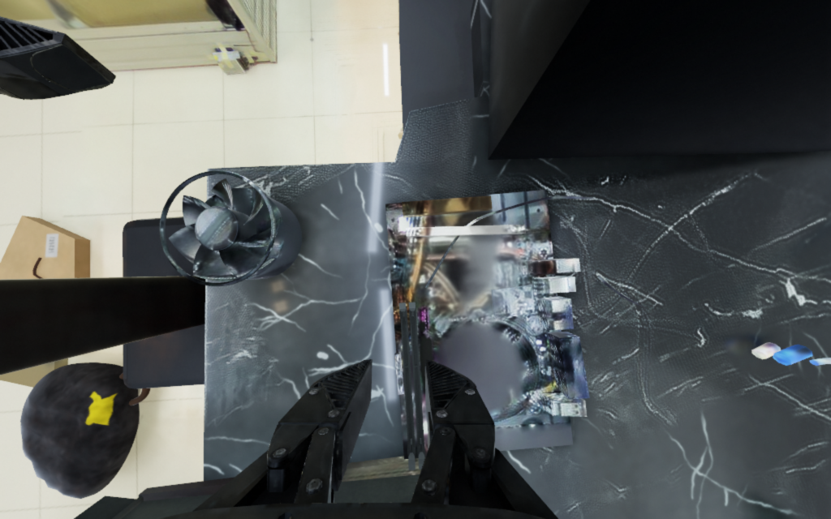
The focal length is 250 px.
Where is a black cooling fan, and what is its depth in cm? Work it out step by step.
Location: (231, 238)
Endpoints: (193, 281), (261, 189)
Size in the image = √((261 - 193)² + (281 - 189)²) = 114 px
Real size ≈ 9.7 cm
Depth = focal length × real size / size in the image = 250 × 9.7 / 114 = 21.3 cm
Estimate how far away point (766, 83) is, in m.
0.173
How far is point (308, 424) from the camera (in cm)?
9.5
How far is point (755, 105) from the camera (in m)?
0.196
